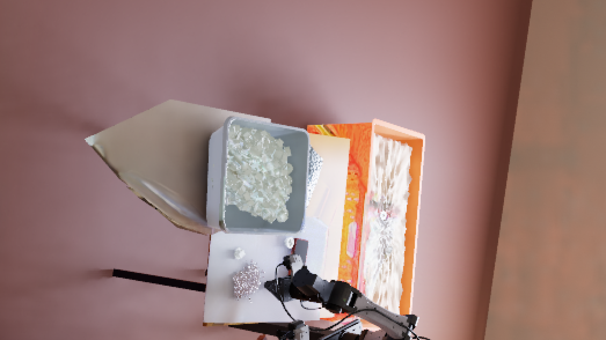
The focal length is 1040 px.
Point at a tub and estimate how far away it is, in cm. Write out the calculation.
Location: (240, 170)
Edge pixels: (254, 234), (260, 121)
Size in pixels = √((260 - 254)² + (234 - 121)²) = 113 px
Real size ≈ 30.0 cm
Depth = focal length × real size / size in pixels = 1040 × 30.0 / 113 = 276.1 cm
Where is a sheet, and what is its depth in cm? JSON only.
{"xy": [170, 180], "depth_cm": 267.9}
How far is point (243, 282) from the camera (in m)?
2.92
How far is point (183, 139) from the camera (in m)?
2.69
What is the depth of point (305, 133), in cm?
285.2
